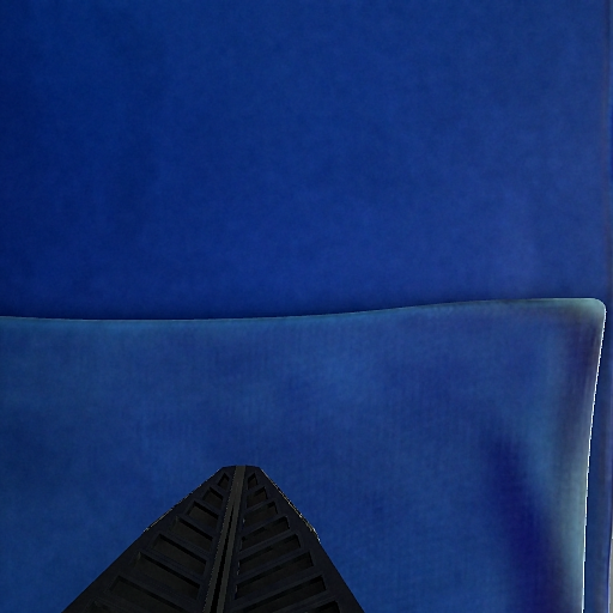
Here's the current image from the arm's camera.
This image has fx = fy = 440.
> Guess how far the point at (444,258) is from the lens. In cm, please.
15.3 centimeters
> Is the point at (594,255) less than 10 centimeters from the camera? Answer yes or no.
no
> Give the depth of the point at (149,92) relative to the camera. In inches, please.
6.0 inches
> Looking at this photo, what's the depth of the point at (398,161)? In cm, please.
15.2 centimeters
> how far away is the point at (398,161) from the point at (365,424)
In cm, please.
9.1 centimeters
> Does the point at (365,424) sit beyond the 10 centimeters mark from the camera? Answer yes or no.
yes
